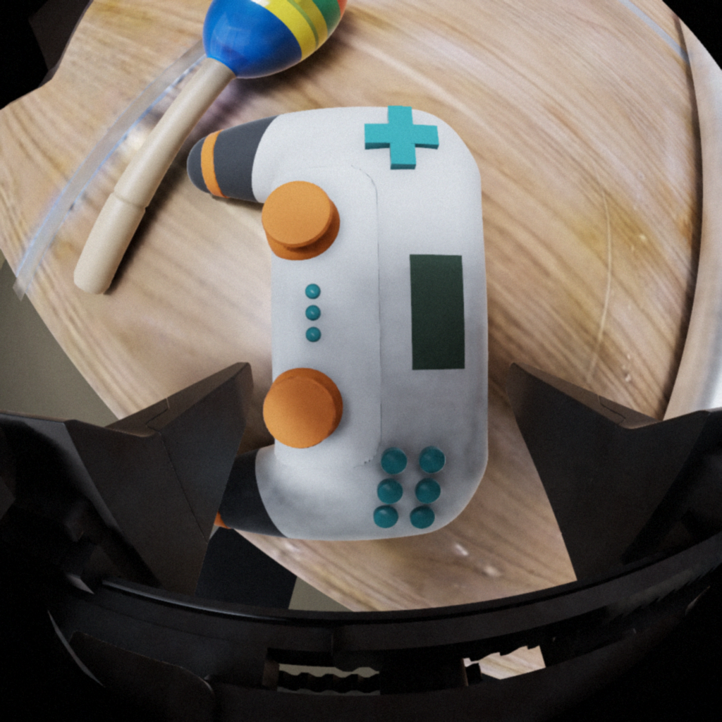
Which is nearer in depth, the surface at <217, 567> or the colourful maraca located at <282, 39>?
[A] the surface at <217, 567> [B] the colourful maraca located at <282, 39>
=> [B]
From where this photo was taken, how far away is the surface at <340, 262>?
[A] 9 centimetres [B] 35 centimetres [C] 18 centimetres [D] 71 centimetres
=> [A]
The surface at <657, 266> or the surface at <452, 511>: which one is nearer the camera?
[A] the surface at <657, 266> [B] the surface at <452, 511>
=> [B]
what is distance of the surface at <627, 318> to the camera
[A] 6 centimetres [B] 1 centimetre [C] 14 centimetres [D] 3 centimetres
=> [C]
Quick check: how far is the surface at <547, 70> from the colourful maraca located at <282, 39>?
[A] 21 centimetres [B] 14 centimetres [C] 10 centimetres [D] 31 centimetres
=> [B]
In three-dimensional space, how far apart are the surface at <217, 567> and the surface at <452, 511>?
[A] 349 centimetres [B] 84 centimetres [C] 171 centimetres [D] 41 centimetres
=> [D]
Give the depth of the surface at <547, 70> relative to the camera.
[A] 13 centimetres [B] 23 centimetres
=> [A]
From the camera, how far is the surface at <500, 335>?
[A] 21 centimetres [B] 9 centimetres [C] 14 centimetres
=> [C]
